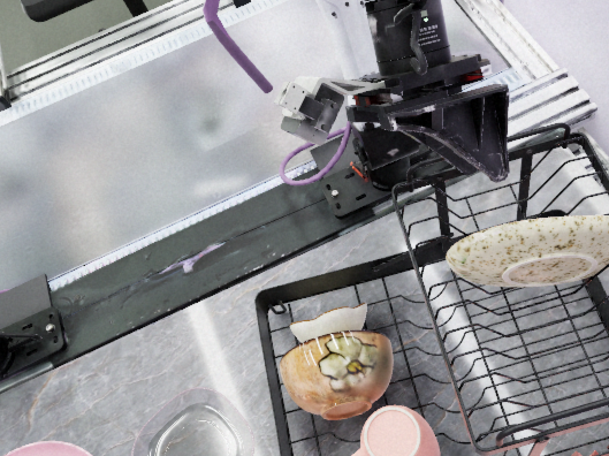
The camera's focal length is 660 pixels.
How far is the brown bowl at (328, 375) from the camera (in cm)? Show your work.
Actual span ≈ 12.2 cm
Opposite edges: (284, 386), (392, 365)
Span in pixels = √((392 − 284)² + (386 − 365)²) = 110 px
Distance from the camera = focal length × actual span / span in pixels = 660 × 12.2 / 110 = 73.2 cm
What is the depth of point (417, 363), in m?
0.820
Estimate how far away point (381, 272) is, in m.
0.850
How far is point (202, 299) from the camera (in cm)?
92.3
